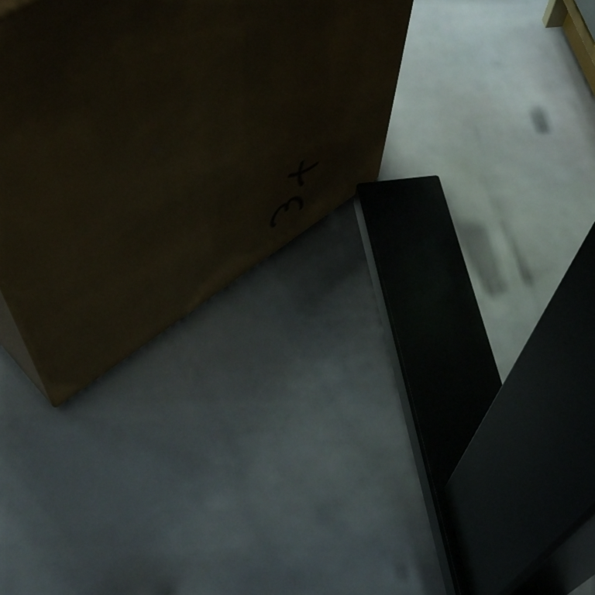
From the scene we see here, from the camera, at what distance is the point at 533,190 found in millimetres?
756

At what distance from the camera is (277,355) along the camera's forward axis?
0.66 m

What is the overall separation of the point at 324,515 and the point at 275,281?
191 mm

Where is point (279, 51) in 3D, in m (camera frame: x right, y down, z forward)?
(-0.011, -0.146, 0.522)

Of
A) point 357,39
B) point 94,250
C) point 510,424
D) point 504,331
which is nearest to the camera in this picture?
point 510,424

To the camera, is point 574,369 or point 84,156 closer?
point 574,369

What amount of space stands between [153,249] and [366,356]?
0.19m

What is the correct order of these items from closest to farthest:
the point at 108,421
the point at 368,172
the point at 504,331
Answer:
1. the point at 108,421
2. the point at 504,331
3. the point at 368,172

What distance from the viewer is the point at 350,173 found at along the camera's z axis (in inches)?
27.78

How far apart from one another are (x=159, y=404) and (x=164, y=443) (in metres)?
0.03

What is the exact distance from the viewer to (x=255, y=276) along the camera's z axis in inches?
27.37

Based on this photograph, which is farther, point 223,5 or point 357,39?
point 357,39

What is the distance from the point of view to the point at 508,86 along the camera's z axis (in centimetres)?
82.0

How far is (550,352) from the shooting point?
0.37m

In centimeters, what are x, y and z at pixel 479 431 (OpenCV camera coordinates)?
(10.0, 7.4, 48.2)

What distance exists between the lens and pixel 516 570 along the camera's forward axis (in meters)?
0.45

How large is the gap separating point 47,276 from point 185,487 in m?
0.18

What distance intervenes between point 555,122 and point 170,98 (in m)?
0.45

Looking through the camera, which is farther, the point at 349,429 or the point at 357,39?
the point at 349,429

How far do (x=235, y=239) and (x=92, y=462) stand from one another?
0.619 ft

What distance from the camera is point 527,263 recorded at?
715mm

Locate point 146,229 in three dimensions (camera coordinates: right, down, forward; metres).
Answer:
(-0.095, -0.043, 0.551)

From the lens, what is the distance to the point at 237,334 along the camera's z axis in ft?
2.19
